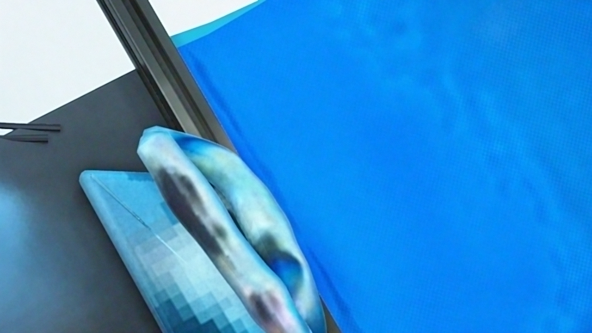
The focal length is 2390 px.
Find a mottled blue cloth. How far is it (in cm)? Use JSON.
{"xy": [255, 273], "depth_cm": 115.5}
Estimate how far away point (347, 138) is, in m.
1.27
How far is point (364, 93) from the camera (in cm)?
127.6
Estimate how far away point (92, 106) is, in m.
1.24
